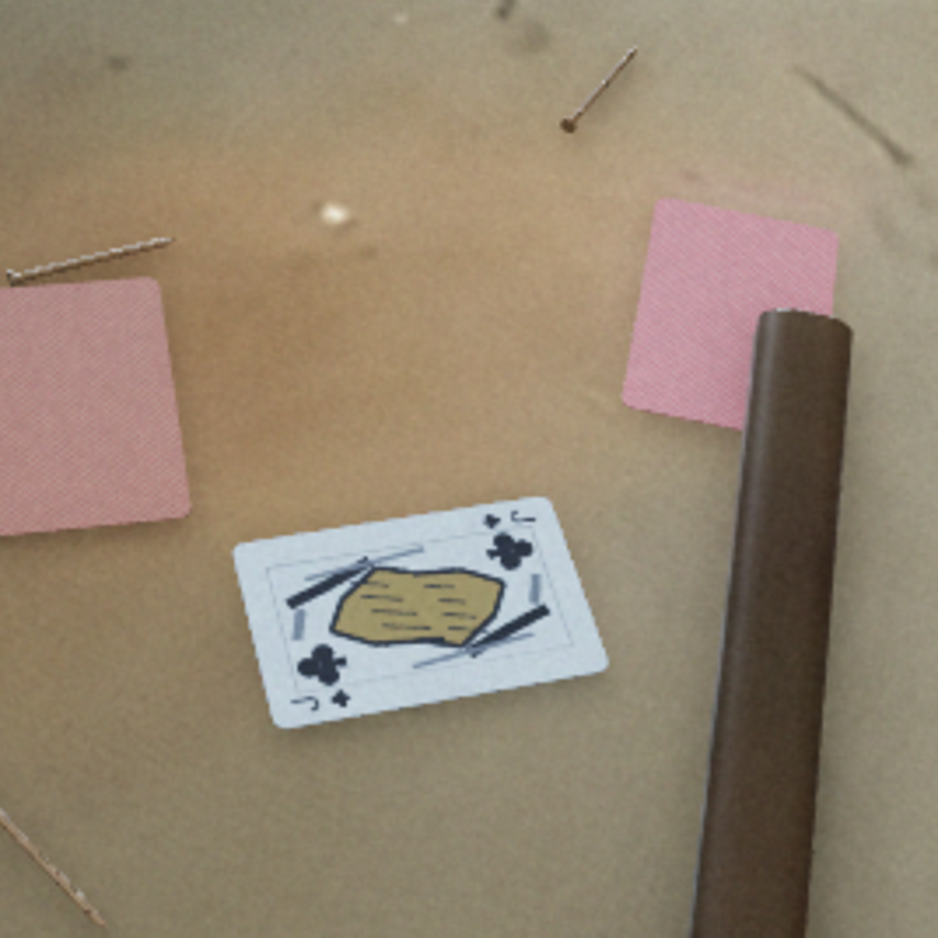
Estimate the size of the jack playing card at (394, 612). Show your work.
Real size ≈ 8.6 cm
Edges: (252, 638), (576, 580)
Size in pixels = √((576 − 252)² + (638 − 580)²) = 329 px
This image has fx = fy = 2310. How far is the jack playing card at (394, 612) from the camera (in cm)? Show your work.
Depth = focal length × real size / size in pixels = 2310 × 8.6 / 329 = 60.4 cm
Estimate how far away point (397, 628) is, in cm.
59.1
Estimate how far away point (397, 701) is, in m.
0.57
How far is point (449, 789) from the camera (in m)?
0.56
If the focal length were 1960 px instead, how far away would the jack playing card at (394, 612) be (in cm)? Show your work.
Depth = focal length × real size / size in pixels = 1960 × 8.6 / 329 = 51.2 cm
